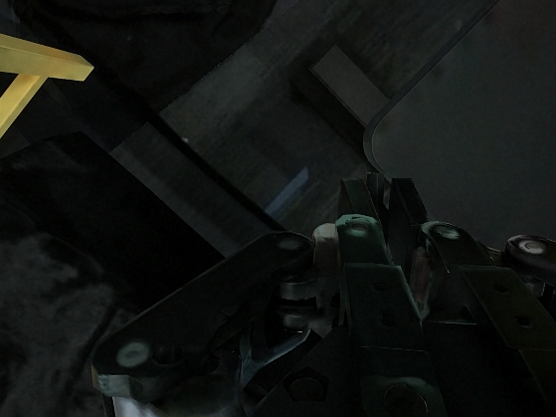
| the spot at (323, 41) z distance from camera | 1.106 metres |
| the spot at (269, 213) z distance from camera | 1.177 metres |
| the spot at (342, 69) z distance from camera | 0.997 metres |
| the spot at (246, 364) z distance from camera | 0.112 metres |
| the spot at (248, 78) z distance from camera | 1.111 metres |
